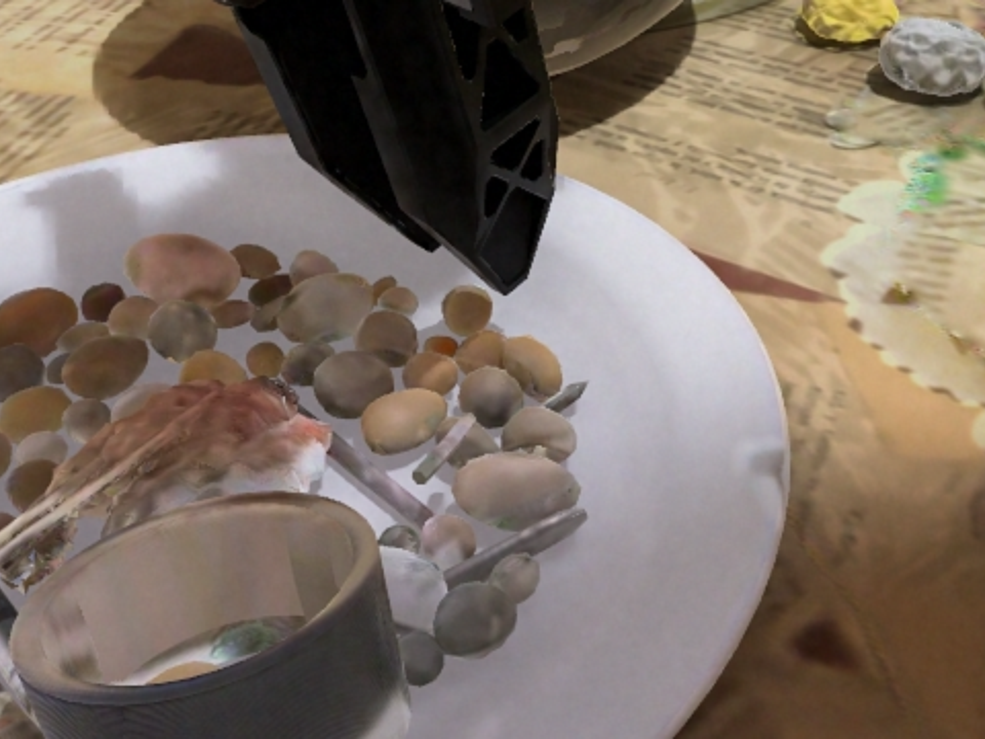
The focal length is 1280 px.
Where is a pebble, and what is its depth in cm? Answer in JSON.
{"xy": [337, 376], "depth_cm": 20.5}
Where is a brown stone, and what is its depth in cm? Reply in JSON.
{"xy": [460, 308], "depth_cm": 22.3}
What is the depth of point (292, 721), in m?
0.134
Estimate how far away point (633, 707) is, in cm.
14.8
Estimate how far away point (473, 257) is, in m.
0.201
